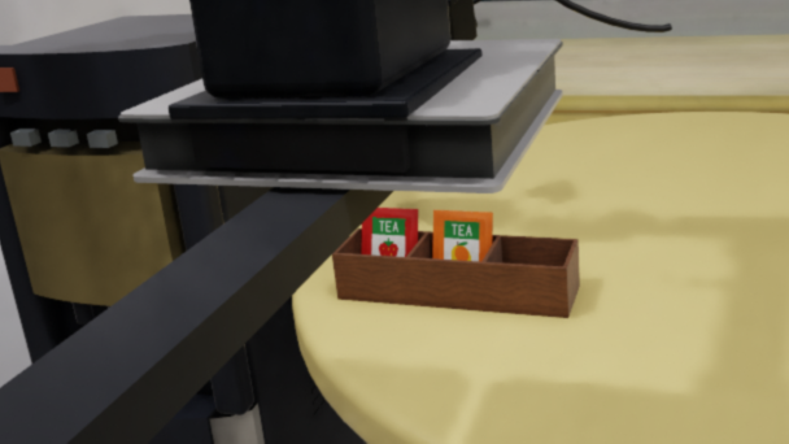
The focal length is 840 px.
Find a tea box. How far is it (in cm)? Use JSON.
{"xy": [522, 282], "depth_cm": 79.7}
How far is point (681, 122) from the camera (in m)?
1.37
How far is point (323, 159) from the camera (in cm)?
38.7
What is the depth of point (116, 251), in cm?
92.5
